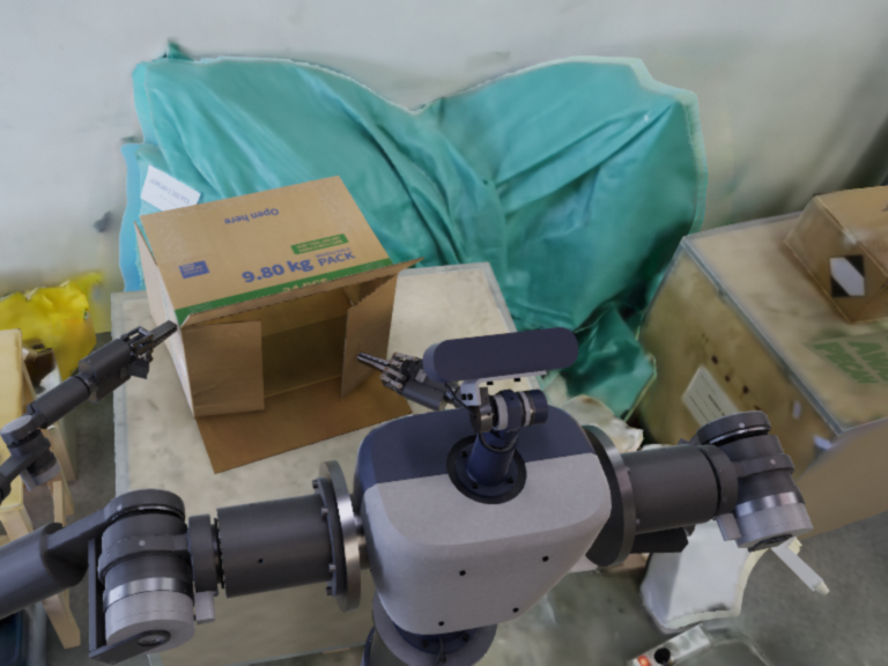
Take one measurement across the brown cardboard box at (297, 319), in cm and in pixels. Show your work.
Actual size: about 53.9 cm
Edges: (259, 192), (333, 437)
Size in the image = sqrt((333 - 259)^2 + (437 - 192)^2) = 256 px
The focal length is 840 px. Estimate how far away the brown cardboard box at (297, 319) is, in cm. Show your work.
Distance from the camera = focal length * actual size / size in the image = 840 * 53.9 / 256 = 176.9 cm
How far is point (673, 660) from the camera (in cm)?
219.9
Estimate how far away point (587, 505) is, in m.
0.929
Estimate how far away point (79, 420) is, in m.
2.577
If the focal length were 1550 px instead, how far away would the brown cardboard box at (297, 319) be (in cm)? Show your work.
Distance from the camera = focal length * actual size / size in the image = 1550 * 53.9 / 256 = 326.3 cm
